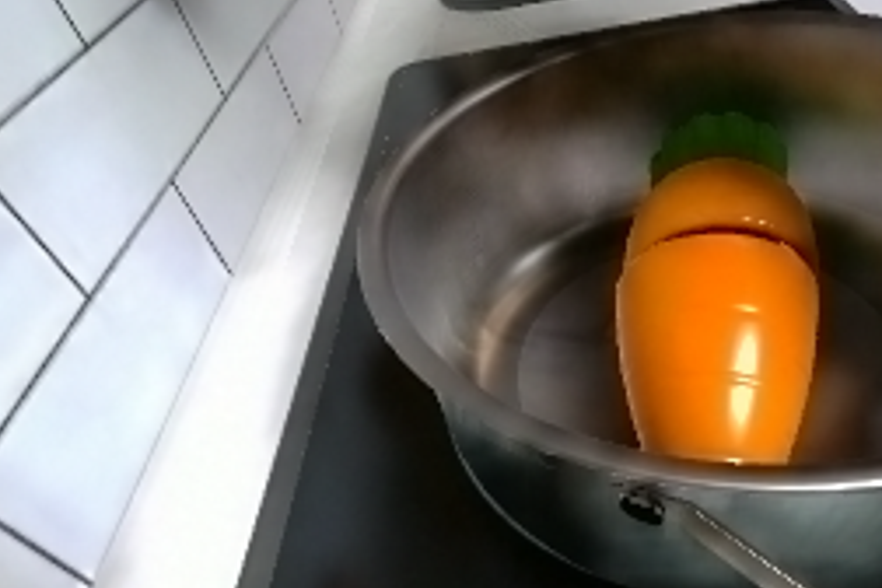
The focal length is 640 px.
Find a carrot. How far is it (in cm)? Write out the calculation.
Location: (691, 365)
Endpoints: (620, 344), (815, 344)
Size in pixels = 815 - 620 = 195 px
Physical size ≈ 3.2 cm
Depth = focal length · physical size / size in pixels = 640 · 3.2 / 195 = 10.5 cm
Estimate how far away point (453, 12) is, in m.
0.337
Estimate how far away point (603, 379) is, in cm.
14.2
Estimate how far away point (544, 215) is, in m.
0.169
